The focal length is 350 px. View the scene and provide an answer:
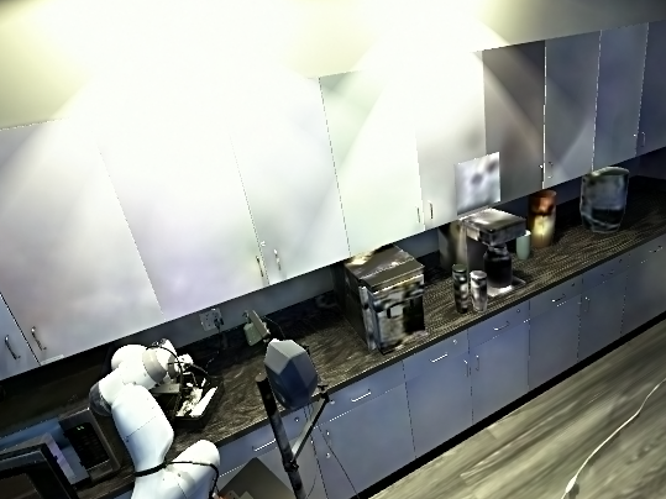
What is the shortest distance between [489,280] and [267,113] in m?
1.587

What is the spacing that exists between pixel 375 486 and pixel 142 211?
189.1 cm

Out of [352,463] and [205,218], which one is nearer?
[205,218]

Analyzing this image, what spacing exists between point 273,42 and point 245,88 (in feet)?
0.737

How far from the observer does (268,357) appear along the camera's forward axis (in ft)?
3.231

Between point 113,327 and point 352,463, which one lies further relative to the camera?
point 352,463

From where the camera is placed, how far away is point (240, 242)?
163.3 cm

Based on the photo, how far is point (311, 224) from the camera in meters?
1.732

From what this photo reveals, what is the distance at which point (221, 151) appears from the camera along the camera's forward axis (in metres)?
1.463

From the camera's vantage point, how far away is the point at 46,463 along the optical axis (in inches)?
51.57

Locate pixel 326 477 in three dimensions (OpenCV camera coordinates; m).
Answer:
(-0.027, 1.133, 1.958)

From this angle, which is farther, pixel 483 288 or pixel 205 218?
pixel 483 288

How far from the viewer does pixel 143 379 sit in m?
1.146

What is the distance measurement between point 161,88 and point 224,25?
1.145 feet

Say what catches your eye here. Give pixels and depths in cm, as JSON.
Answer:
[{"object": "cabinet door", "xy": [19, 178], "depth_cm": 125.4}]

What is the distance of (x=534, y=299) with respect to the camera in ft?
7.015

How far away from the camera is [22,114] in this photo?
119.7cm

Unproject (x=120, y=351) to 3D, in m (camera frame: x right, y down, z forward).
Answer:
(-0.696, 0.321, 1.229)
